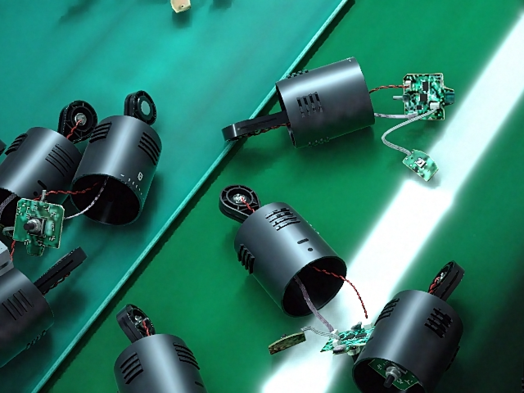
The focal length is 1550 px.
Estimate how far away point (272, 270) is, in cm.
108.6
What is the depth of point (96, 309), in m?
1.122
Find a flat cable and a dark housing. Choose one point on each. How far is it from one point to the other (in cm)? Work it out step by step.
Flat cable: at (316, 313), depth ≈ 109.5 cm
Dark housing: at (413, 340), depth ≈ 102.4 cm
Difference in the image plane ≈ 6.5 cm
Depth difference = 109.5 - 102.4 = 7.1 cm
Distance = sqrt(difference in the image plane^2 + depth difference^2) = sqrt(6.5^2 + 7.1^2) = 9.6 cm
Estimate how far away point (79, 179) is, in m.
1.165
